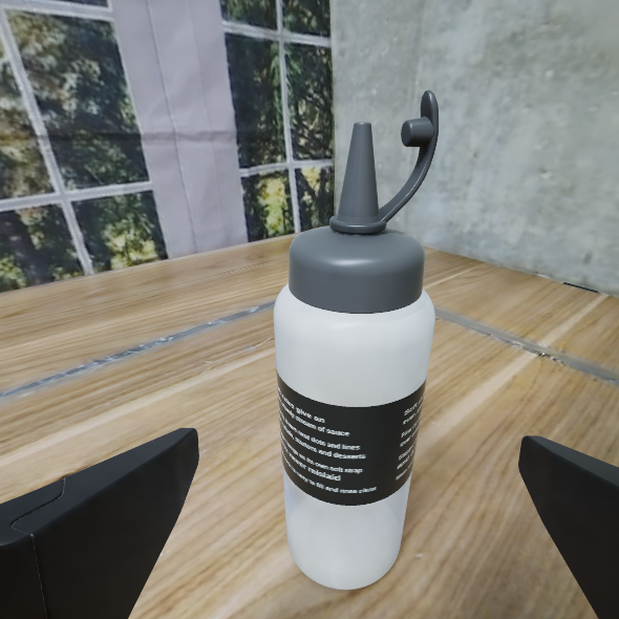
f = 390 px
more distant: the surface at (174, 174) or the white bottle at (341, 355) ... surface at (174, 174)
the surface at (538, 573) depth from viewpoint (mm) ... 183
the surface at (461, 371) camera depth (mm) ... 345
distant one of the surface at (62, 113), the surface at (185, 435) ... surface at (62, 113)
